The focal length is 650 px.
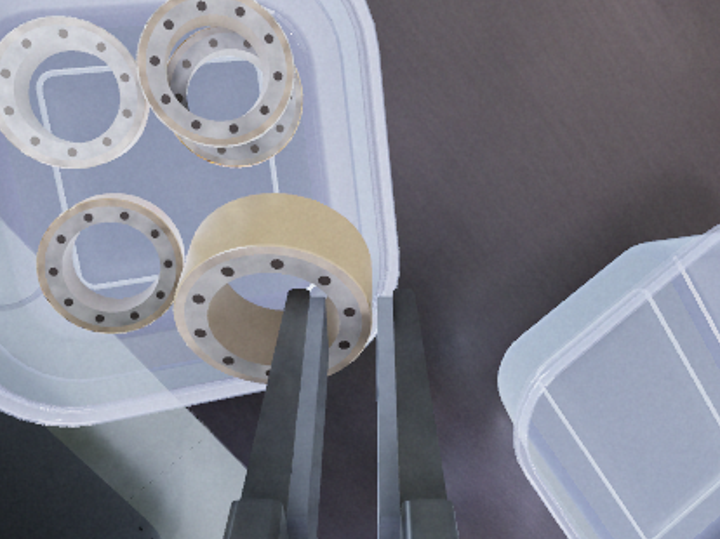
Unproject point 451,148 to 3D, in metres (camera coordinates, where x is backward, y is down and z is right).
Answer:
(-0.235, -0.044, 0.033)

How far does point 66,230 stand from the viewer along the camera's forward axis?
0.189 meters

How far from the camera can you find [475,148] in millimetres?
237

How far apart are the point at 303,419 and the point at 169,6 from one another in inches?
4.64

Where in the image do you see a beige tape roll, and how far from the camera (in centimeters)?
(265, 37), 17.5 centimeters

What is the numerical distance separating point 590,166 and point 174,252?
6.20 inches

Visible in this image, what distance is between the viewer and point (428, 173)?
0.769ft

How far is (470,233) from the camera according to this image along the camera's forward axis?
0.243m

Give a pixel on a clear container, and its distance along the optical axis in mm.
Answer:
(658,388), 275 mm

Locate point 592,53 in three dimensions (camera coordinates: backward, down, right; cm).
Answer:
(-24.1, -8.0, 8.6)

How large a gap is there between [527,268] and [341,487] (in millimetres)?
111

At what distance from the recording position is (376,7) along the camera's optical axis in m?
0.219

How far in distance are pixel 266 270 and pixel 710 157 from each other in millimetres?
215

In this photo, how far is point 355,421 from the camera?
24.6 centimetres

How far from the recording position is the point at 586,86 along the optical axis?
9.57 inches

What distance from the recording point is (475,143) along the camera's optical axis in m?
0.237
